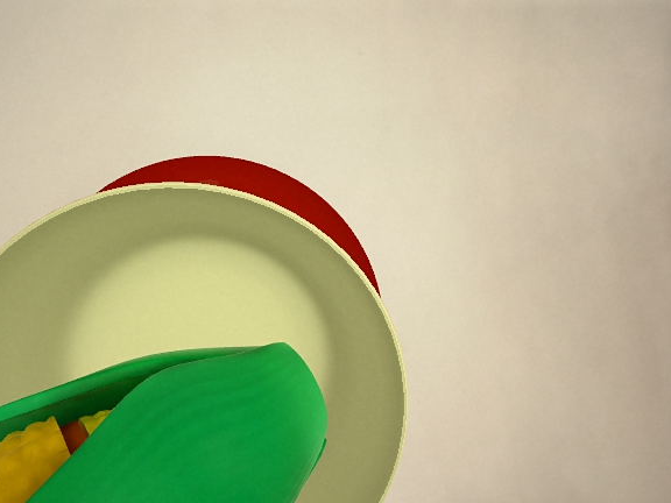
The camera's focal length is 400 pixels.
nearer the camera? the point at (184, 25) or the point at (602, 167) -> point at (184, 25)
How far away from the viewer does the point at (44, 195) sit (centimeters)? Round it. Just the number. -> 11
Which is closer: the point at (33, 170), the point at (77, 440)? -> point at (77, 440)
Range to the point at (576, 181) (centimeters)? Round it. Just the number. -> 18
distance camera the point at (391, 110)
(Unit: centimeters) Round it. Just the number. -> 16
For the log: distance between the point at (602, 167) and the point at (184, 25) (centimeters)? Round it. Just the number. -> 18
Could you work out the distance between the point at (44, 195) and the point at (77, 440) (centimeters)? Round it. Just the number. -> 9
